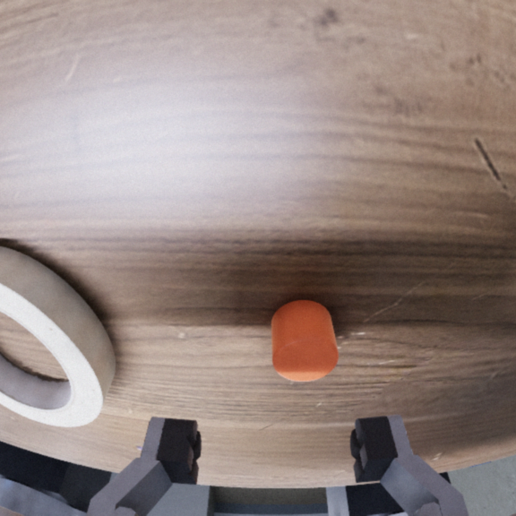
Tell the distance of the fingers tips to the tape roll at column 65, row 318. Report lengths in centimetres.
That's about 9.8 cm.

lateral/vertical alignment correction for the spot at column 152, row 194
Report lengths in centimetres.
Roughly 4.5 cm left and 6.1 cm up.

Fingertips to the orange cap, what's the distance in centimetres?
3.2 cm away.

Find the gripper displacement, left-right and up-down in the camera view, that aligns it with the spot at column 150, row 81. Report lengths in centimetres.
I'd say 4.2 cm left and 10.2 cm up.

Are the gripper and the spot at column 143, row 165 aligned to within 5 cm?
nope

how far is the spot at column 143, row 165 in front of gripper along the direction its pointing
Report lengths in centimetres.
5.4 cm along the approach axis.

How far does the arm still need to advance before the fingertips are even with the spot at column 150, row 81 in centimetres?
Still 5.4 cm.

